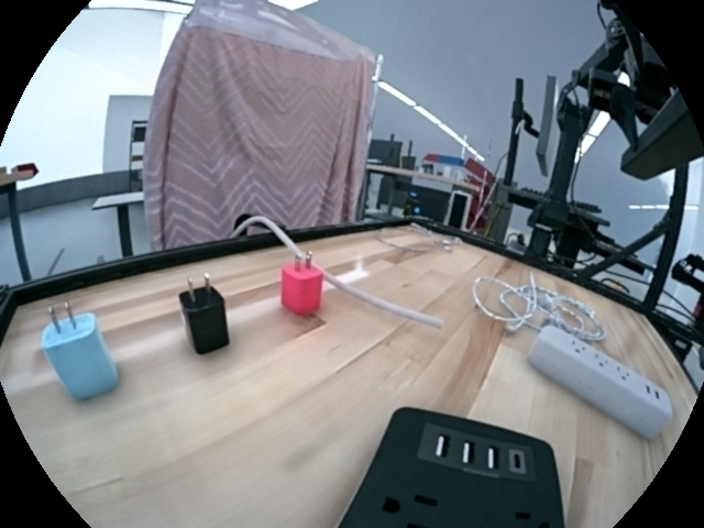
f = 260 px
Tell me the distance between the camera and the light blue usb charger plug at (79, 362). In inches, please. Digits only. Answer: 3.1
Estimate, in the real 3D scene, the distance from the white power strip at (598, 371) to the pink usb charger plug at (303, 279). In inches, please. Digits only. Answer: 10.7
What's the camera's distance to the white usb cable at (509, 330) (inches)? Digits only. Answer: 9.1
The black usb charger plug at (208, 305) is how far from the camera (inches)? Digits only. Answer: 5.9
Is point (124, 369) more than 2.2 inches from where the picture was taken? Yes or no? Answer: Yes
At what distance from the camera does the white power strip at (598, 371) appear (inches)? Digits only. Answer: 5.0
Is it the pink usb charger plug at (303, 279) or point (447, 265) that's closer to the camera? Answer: pink usb charger plug at (303, 279)
